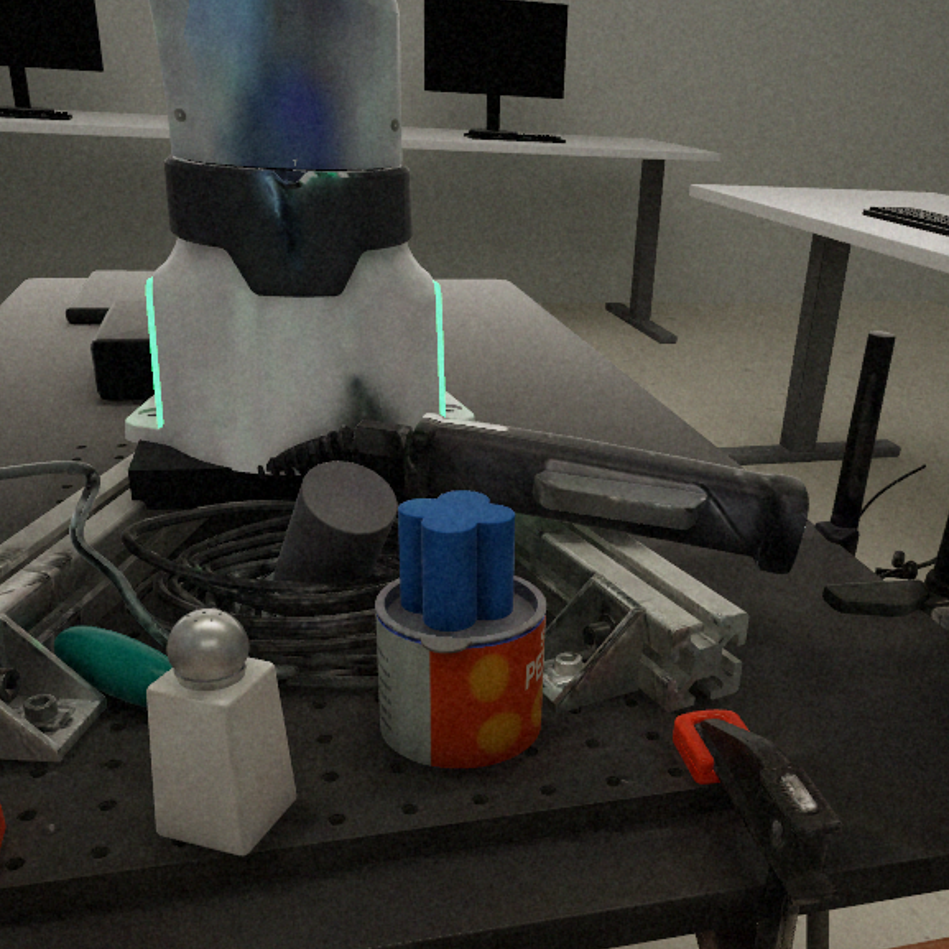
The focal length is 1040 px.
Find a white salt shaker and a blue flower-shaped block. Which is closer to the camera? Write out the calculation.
White salt shaker: pixel (234, 724), depth ≈ 32.5 cm
Blue flower-shaped block: pixel (436, 551), depth ≈ 37.1 cm
Compare the depths: 32.5 < 37.1
Answer: white salt shaker
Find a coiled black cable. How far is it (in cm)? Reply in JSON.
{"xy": [333, 634], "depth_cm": 43.8}
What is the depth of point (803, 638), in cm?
52.8
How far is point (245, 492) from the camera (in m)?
0.527
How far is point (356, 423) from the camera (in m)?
0.525
